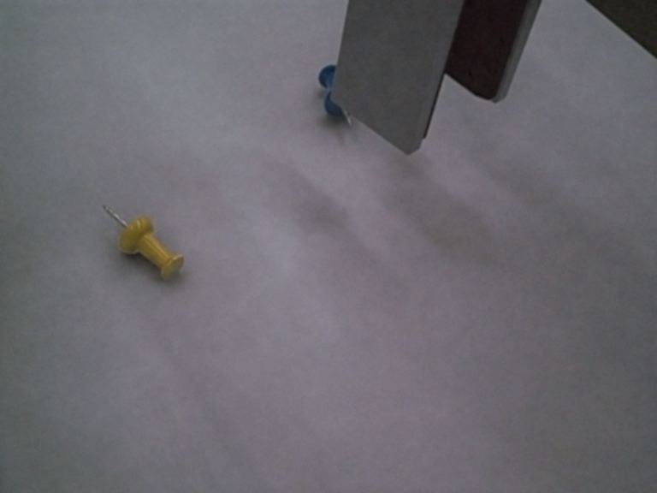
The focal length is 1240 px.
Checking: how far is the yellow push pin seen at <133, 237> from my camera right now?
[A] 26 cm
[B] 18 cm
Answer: [A] 26 cm
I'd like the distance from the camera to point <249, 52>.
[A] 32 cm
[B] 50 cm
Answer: [A] 32 cm
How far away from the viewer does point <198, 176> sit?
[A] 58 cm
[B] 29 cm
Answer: [B] 29 cm
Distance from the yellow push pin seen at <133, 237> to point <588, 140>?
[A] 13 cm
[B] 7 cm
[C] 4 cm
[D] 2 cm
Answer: [A] 13 cm
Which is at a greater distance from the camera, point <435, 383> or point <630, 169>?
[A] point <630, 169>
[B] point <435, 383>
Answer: [A] point <630, 169>
